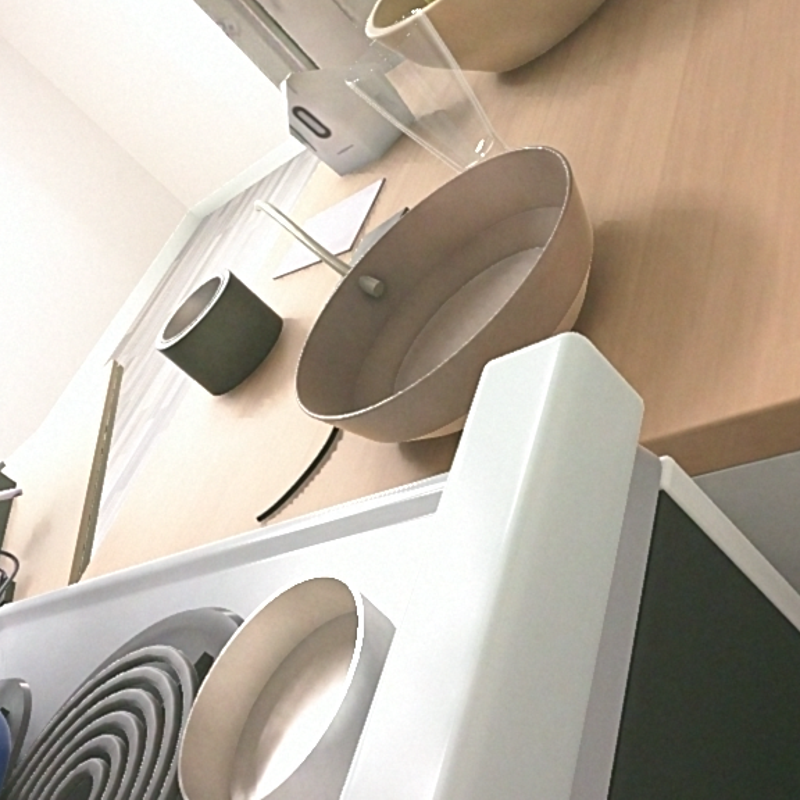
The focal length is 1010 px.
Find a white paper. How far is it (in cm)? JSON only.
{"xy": [336, 222], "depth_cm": 96.5}
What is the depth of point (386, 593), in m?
0.45
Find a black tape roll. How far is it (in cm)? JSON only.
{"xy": [206, 345], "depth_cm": 83.8}
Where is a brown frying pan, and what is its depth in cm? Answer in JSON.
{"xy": [529, 260], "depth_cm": 63.0}
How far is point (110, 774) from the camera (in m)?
0.49
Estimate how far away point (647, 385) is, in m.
0.47
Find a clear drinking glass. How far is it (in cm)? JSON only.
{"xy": [424, 103], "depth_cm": 65.9}
